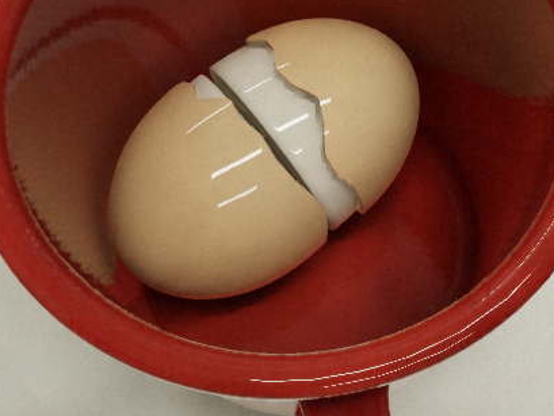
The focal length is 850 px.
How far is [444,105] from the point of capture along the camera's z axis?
0.182 m

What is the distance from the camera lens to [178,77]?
18.2 centimetres

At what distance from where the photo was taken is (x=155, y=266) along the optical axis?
16.1 centimetres

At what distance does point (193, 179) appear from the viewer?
15.5cm

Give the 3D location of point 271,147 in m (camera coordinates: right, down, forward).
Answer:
(-0.001, -0.012, 0.166)

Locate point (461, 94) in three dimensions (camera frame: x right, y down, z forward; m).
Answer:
(0.038, -0.023, 0.172)

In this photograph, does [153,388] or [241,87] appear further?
[153,388]

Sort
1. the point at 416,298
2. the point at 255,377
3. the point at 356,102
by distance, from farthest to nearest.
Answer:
the point at 416,298 > the point at 356,102 > the point at 255,377

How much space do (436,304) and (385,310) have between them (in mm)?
11

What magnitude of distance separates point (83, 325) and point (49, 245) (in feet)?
0.042

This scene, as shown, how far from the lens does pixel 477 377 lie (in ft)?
0.603

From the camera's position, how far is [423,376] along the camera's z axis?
185 millimetres

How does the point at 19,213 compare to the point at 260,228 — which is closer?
the point at 19,213

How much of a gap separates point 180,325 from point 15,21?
84 millimetres

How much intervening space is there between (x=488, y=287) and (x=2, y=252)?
6.3 cm

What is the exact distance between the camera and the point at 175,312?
7.51 inches

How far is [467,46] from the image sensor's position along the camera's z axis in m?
0.158
